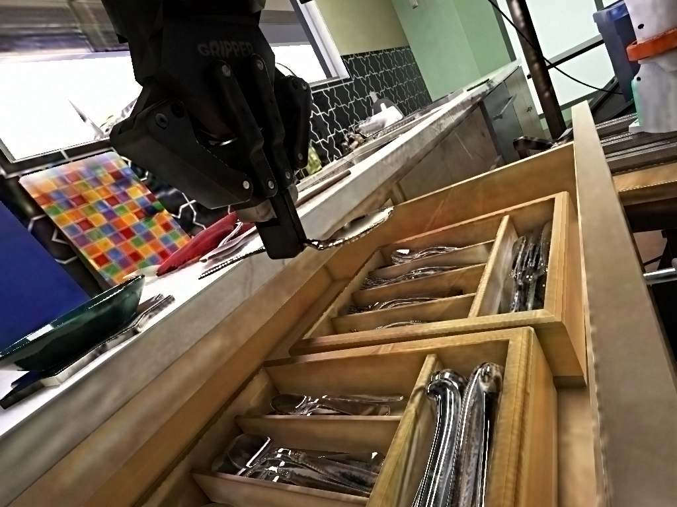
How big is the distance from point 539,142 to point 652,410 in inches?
32.28

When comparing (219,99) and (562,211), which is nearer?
(219,99)

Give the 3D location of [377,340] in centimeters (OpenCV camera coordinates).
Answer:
(4.2, 9.4, 39.9)

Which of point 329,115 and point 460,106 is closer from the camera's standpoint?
point 460,106

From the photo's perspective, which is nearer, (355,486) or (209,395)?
(355,486)

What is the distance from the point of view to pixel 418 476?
264 millimetres

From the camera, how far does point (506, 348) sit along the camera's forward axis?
29.7cm

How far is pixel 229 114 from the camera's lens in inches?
6.97

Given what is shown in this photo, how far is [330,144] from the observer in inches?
67.65

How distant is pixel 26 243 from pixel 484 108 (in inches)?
56.28

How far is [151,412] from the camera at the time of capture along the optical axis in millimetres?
308

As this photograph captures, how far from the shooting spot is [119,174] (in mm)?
930

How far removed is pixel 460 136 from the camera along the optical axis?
1.098 meters

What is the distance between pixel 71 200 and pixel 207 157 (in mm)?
859

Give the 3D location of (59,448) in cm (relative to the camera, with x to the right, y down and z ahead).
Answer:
(-17.5, 12.3, 23.5)

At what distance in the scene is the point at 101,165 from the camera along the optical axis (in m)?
0.912

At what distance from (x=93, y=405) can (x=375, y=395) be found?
24.0cm
